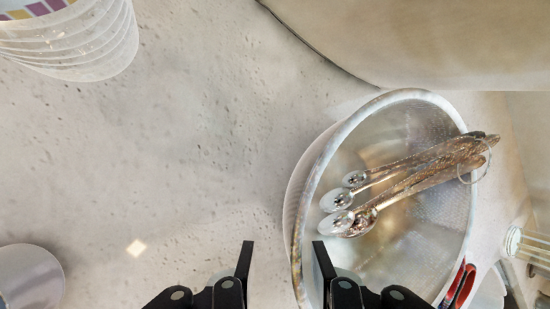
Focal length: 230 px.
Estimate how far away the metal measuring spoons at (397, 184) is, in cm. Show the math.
Actual span: about 15.6 cm
Opposite edges: (324, 218), (500, 137)
Apparent span = sqrt((500 - 324)^2 + (218 - 137)^2) = 194 px
Depth = focal length * actual span / apparent span = 230 * 15.6 / 194 = 18.5 cm
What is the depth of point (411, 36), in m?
0.131
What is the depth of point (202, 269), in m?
0.182
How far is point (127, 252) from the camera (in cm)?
15.6
